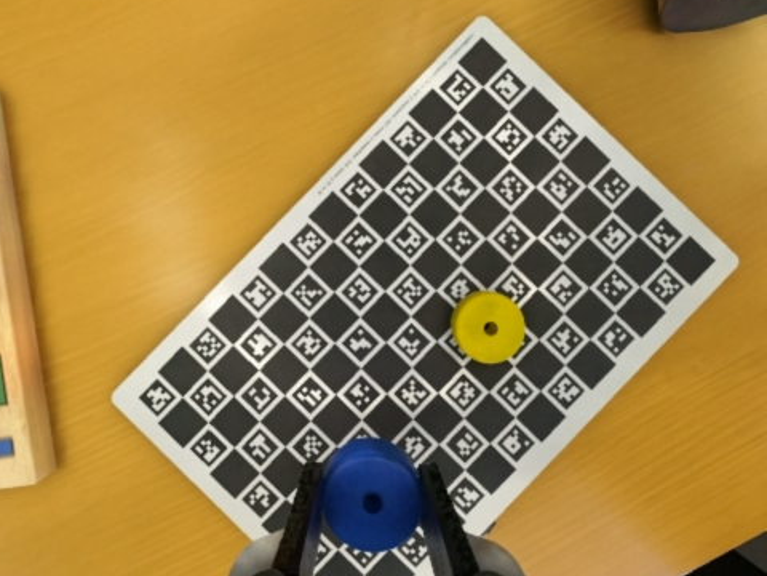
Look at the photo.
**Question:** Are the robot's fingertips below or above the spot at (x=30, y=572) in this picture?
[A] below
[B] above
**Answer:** [B]

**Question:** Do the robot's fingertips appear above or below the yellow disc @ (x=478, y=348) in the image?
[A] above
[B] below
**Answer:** [B]

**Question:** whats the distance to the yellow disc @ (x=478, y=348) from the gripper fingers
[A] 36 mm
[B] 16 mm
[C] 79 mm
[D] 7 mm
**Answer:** [C]

